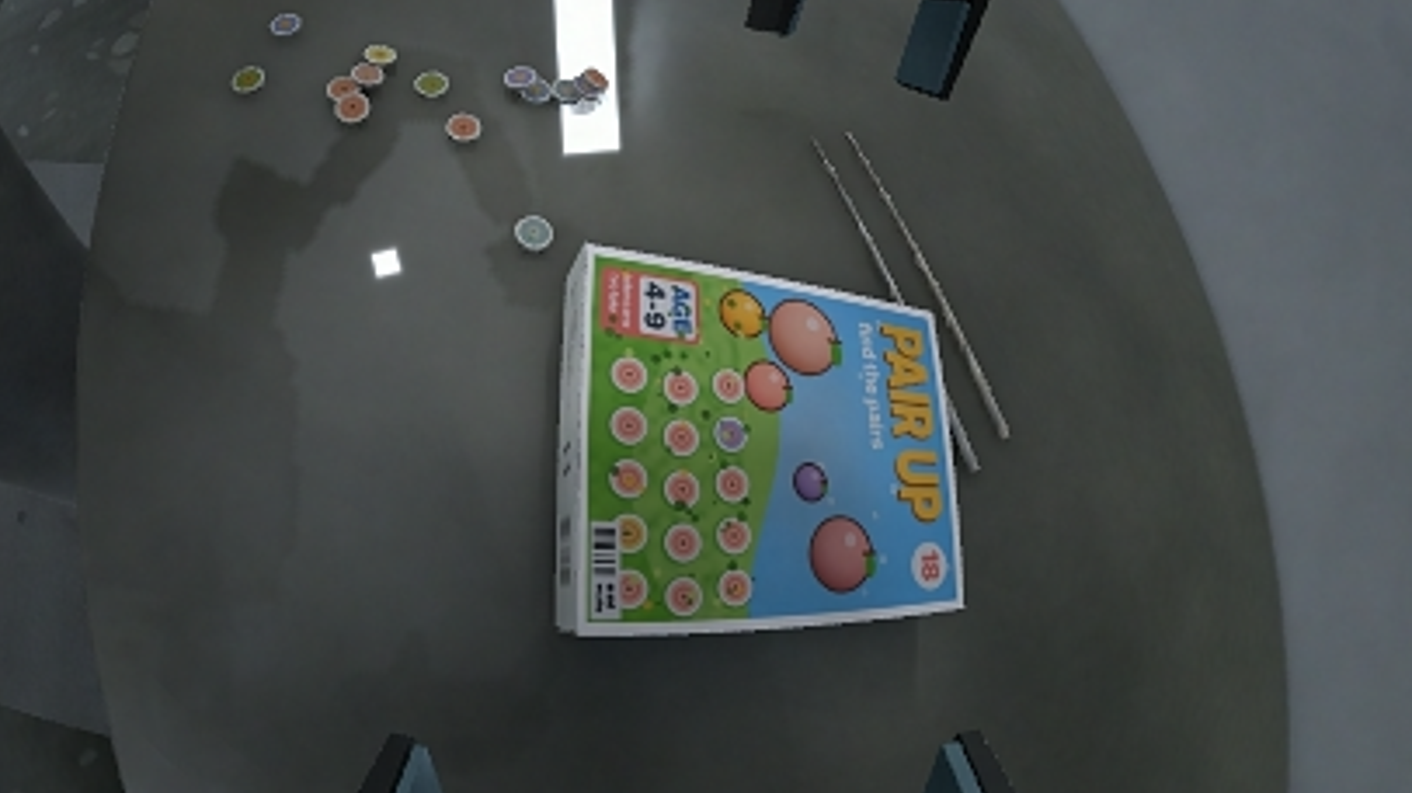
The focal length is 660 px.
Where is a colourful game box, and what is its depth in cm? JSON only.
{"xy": [683, 474], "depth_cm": 24.7}
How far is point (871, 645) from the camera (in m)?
0.296
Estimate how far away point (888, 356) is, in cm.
30.4
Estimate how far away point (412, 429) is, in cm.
24.8
